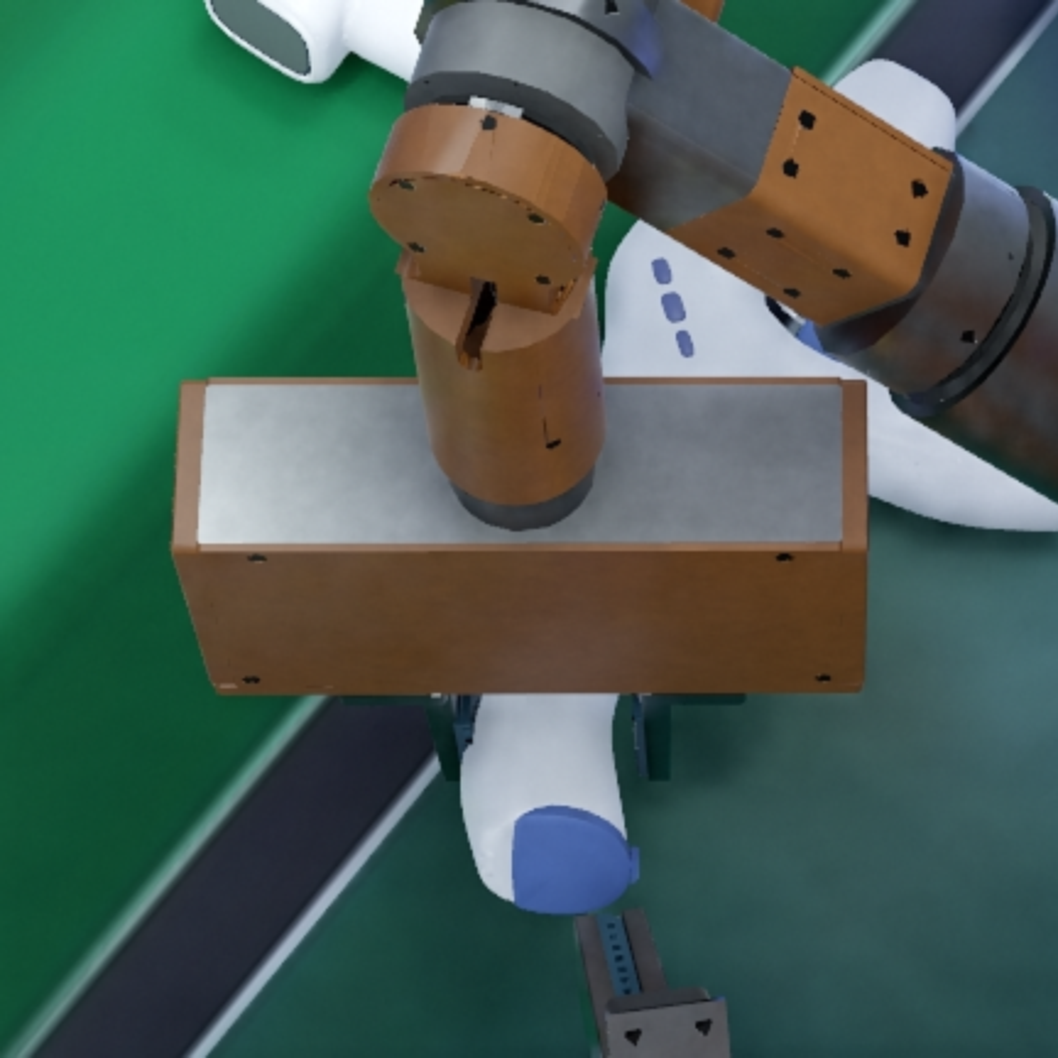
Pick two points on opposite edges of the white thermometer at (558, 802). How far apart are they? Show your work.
True size ≈ 3.9 cm
Opposite edges: (463, 808), (619, 799)
Size in the image = √((619 − 463)² + (808 − 799)²) = 156 px
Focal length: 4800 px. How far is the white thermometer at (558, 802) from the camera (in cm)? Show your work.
Distance from the camera = focal length × true size / size in the image = 4800 × 3.9 / 156 = 120.0 cm
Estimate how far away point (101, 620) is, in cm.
138.7
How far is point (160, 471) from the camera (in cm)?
141.5
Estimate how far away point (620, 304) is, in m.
1.393
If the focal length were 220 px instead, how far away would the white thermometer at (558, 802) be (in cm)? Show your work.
Distance from the camera = focal length × true size / size in the image = 220 × 3.9 / 156 = 5.5 cm
